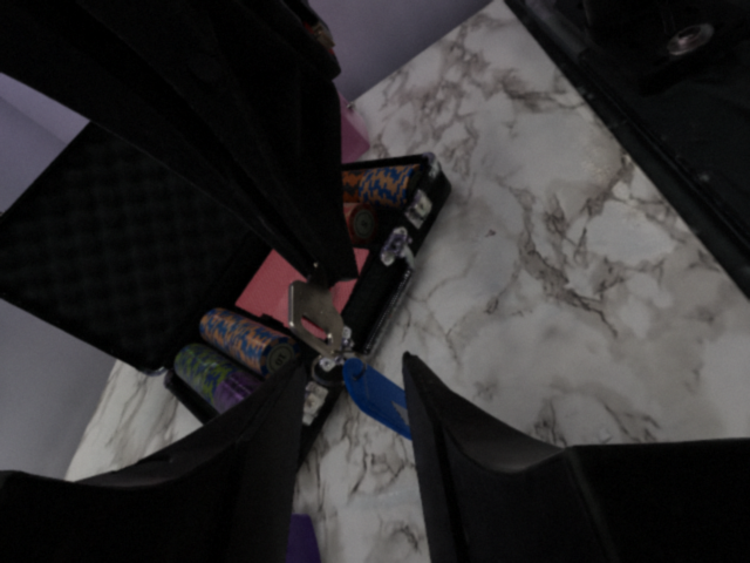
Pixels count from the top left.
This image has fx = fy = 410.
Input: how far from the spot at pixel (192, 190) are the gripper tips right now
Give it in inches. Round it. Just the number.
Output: 16
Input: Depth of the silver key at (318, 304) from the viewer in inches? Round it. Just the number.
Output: 5
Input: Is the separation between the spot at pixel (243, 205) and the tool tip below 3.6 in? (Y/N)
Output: Y
